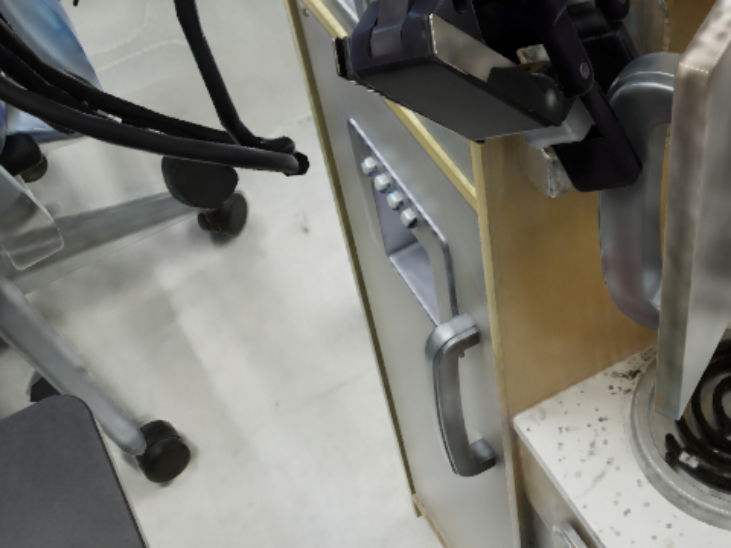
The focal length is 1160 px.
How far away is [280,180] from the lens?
168.6cm

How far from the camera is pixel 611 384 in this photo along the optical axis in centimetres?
70.9

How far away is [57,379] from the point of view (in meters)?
1.37

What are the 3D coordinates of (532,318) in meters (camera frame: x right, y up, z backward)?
(0.092, -0.025, -0.642)

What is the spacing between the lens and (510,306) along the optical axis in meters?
0.62

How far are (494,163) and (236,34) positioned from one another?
1453mm

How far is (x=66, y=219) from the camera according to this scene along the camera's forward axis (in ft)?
5.58

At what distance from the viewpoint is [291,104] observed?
179.0cm

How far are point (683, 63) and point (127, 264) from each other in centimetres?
140.3

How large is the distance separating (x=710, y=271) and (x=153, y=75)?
162.6cm

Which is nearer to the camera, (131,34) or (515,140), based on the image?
(515,140)

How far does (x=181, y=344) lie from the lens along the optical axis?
1517 mm

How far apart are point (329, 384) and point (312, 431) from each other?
0.229ft

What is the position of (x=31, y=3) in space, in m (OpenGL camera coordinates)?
(-0.303, 0.245, -1.049)

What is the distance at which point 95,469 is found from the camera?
0.56m

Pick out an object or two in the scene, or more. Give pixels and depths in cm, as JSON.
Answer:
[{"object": "microwave door", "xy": [730, 203], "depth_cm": 35.4}]

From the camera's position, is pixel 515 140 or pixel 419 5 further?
pixel 515 140

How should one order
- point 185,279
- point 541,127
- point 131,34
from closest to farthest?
1. point 541,127
2. point 185,279
3. point 131,34
